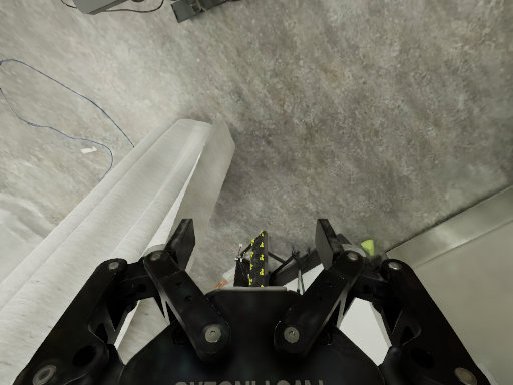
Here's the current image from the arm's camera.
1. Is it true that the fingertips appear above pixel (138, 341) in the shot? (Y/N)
Y
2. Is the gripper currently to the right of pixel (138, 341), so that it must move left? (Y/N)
Y
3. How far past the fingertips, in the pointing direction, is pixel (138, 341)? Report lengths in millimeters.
~118mm
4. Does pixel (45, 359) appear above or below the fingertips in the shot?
below
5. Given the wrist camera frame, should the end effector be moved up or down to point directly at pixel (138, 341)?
down
